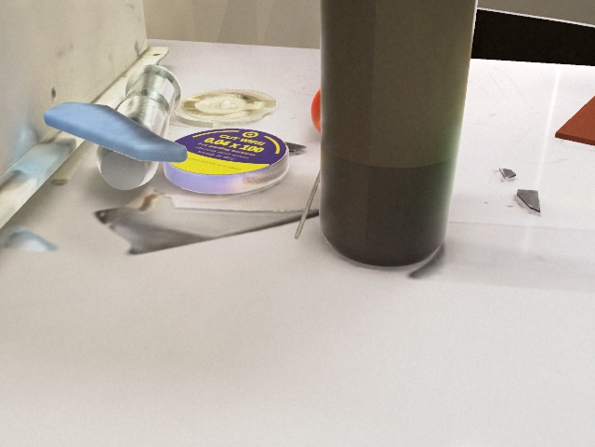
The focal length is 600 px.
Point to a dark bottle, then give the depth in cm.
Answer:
[389, 131], 15.9 cm

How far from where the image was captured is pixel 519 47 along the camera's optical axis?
107.3 cm

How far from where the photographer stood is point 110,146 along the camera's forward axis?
0.195m

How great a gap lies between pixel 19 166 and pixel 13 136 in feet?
0.036

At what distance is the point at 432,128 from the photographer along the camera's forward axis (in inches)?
6.32

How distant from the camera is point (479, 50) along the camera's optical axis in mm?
1151

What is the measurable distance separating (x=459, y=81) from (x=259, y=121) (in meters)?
0.147

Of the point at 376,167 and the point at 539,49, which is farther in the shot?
the point at 539,49

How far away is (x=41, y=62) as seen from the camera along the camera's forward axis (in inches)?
9.28

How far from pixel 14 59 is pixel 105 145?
54mm

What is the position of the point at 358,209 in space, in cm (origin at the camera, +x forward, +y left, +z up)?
(17.3, -1.7, 0.4)

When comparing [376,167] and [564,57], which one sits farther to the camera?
[564,57]

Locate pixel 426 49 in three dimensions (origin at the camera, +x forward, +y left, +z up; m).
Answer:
(0.150, -0.032, 0.043)

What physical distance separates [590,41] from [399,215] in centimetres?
93.8

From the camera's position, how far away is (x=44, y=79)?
0.782ft

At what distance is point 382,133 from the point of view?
16.0 centimetres

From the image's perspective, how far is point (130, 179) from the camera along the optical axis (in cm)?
21.5
